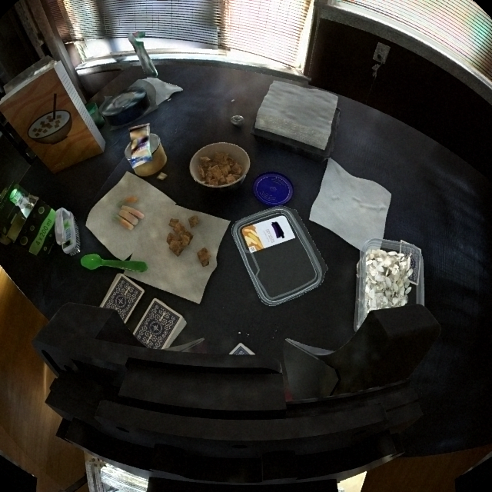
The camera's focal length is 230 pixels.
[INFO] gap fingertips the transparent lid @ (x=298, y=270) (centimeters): 26.4
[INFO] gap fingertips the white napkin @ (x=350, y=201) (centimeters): 41.1
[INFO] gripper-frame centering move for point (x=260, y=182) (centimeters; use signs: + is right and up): [2.9, 3.9]
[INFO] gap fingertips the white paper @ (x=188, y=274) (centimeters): 26.4
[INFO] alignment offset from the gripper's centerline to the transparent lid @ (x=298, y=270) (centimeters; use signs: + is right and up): [9.3, -8.6]
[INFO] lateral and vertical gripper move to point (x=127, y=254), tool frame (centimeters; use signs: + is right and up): [-23.2, -6.8]
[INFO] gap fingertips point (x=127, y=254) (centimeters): 35.0
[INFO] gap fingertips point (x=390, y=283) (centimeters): 32.1
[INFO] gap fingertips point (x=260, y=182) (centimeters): 37.6
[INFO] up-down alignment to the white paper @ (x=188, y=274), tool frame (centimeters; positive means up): -9.2
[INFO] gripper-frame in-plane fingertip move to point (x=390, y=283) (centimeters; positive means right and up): [25.5, -8.4]
